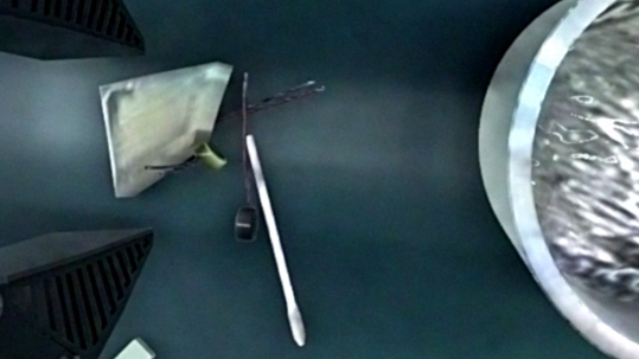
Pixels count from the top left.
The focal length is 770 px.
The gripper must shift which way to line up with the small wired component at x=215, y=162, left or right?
right

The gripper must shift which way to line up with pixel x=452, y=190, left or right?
right

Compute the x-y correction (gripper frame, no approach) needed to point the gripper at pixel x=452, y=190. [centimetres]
right 9.3, down 1.3

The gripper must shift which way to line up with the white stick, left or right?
right

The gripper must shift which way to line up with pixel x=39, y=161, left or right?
left

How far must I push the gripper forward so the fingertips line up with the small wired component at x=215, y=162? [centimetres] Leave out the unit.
1.2

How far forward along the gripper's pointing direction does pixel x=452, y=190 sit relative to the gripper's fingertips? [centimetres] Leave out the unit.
2.0

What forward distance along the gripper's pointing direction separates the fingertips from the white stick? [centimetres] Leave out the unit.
1.7

